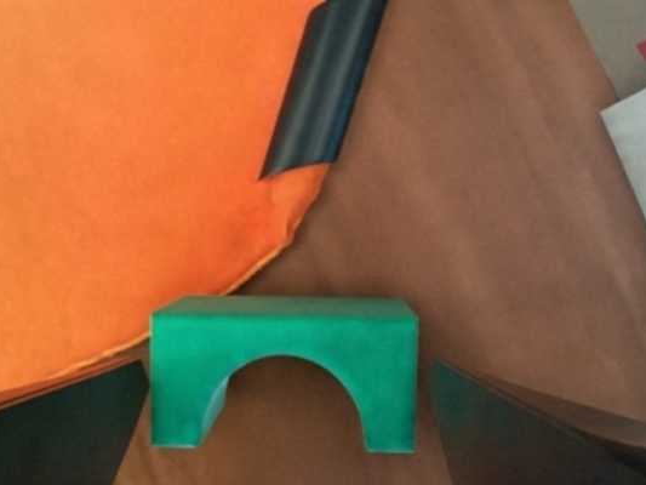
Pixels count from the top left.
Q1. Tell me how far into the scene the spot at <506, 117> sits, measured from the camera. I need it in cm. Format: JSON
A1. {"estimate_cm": 13.0}

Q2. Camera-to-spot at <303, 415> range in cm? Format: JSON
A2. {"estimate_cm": 14.0}

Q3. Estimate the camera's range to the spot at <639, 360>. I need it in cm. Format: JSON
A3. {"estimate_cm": 12.8}

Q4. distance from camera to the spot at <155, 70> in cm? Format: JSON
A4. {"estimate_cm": 13.8}

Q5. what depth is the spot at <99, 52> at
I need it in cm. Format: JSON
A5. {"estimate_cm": 14.0}

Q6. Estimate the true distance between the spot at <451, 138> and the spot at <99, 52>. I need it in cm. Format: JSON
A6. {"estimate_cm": 10.6}

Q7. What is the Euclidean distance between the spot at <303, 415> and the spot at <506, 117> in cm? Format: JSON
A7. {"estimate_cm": 10.3}

